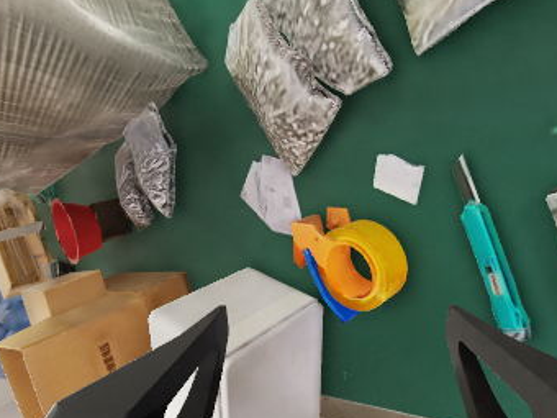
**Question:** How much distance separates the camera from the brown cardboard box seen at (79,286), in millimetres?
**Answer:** 912 mm

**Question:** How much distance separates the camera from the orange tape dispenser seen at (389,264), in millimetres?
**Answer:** 446 mm

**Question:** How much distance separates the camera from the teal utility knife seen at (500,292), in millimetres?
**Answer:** 388 mm

